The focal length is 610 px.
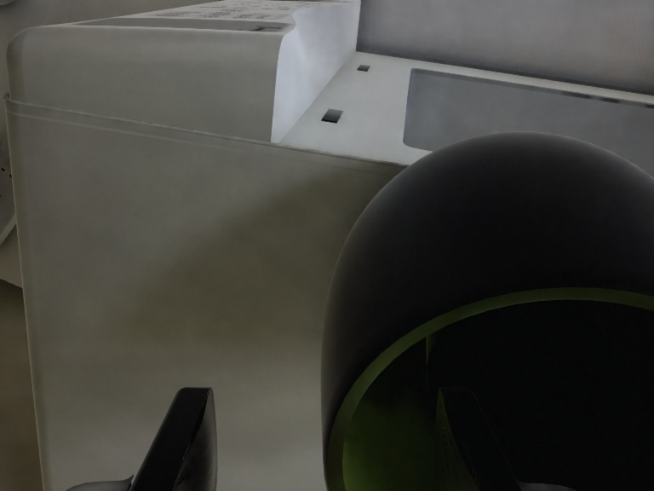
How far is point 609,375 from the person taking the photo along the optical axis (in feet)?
0.452

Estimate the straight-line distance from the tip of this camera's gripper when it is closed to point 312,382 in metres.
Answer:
0.130

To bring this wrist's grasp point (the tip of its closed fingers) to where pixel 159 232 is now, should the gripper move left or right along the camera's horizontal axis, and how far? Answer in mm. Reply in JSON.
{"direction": "left", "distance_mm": 64}

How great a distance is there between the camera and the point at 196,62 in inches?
8.13

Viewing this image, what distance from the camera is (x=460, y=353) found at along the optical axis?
0.141 meters

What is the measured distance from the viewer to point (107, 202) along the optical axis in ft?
0.763

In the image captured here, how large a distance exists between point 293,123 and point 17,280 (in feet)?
1.625

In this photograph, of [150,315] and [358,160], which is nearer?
[358,160]

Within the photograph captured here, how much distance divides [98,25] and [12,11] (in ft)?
1.200

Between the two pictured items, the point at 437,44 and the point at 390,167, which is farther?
the point at 437,44

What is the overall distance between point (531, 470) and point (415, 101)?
1.040 feet

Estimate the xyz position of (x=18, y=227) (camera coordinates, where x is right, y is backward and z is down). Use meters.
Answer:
(-0.124, -0.246, -0.007)

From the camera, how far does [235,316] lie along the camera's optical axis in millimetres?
245

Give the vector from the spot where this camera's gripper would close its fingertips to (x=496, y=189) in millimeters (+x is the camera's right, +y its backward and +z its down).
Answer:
(36, -4, -50)

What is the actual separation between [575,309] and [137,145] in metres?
0.159

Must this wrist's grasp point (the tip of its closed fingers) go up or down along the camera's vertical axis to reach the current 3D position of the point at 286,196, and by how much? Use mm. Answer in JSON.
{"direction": "up", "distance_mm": 56}

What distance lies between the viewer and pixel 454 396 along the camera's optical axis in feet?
0.371

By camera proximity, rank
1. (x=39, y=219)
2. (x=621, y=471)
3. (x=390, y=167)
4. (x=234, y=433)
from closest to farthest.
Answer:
(x=621, y=471) < (x=390, y=167) < (x=39, y=219) < (x=234, y=433)

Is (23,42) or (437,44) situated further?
(437,44)

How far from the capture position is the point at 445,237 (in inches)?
4.76

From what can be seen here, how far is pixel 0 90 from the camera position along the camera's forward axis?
55.0 cm

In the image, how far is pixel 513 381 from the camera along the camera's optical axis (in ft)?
0.467

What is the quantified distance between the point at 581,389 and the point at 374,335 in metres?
0.058

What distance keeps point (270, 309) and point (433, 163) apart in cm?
11.0

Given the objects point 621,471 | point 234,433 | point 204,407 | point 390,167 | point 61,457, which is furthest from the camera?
point 61,457

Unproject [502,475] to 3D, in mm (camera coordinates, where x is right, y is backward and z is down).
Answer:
(26, -90, 34)

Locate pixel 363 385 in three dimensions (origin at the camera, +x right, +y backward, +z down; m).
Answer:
(0.007, -0.114, 0.026)
